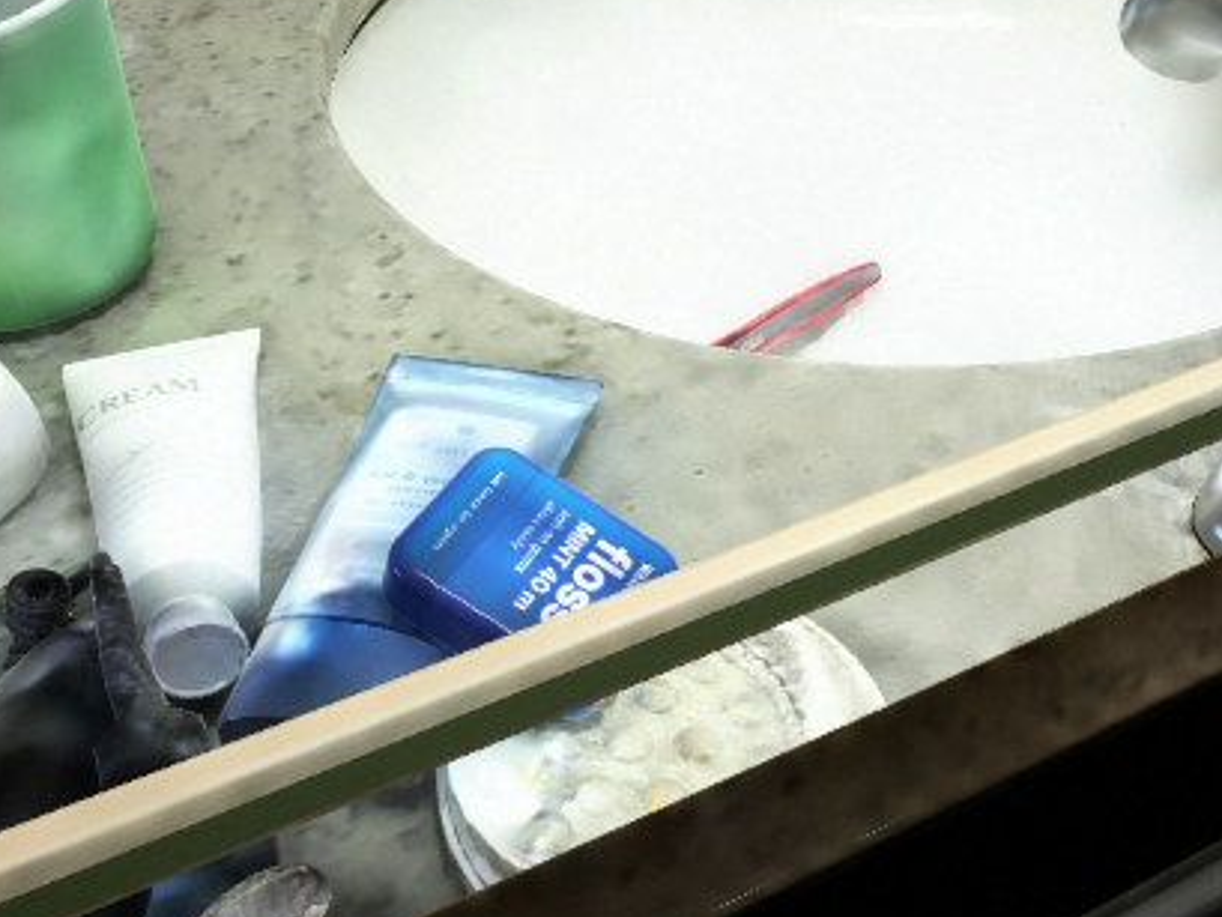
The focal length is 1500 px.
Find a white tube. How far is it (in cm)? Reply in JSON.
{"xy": [177, 506], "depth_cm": 30.9}
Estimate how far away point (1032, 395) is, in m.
0.391
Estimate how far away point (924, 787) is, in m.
0.214
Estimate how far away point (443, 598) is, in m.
0.289
